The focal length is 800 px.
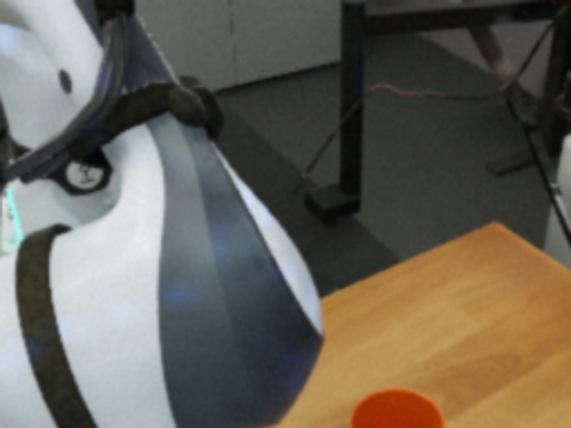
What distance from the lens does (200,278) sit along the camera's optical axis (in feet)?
0.911

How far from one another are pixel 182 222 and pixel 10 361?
0.072m

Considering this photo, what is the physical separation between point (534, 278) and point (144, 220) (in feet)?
2.316

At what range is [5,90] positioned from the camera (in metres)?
0.849

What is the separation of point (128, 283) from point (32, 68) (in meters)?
0.593

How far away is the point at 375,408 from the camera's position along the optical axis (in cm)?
66.8

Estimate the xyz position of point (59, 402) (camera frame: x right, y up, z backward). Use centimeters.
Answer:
(-7.3, -6.3, -28.0)

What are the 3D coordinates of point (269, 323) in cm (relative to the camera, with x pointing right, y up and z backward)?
(-0.5, -3.8, -28.4)

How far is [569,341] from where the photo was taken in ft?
2.686

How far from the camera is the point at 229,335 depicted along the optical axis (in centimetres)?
27.5

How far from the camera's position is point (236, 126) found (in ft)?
4.272

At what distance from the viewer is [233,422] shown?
0.293 m

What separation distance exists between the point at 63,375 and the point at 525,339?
64.2 cm

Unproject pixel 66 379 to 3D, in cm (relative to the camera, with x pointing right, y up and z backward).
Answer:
(-7.1, -5.5, -27.9)

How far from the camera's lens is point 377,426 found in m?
0.678

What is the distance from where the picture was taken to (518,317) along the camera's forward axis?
0.856 m
